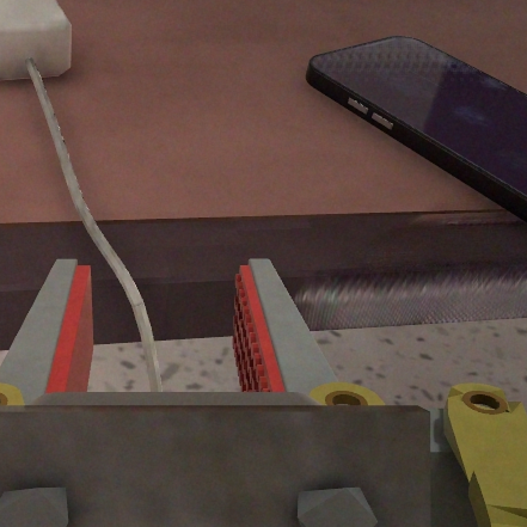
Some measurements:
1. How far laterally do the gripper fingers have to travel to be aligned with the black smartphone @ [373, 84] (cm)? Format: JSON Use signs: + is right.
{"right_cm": 9.3}
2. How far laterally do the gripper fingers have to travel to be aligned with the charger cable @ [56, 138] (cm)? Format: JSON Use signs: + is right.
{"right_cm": -3.8}
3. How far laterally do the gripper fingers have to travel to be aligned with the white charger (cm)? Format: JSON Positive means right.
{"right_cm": -6.1}
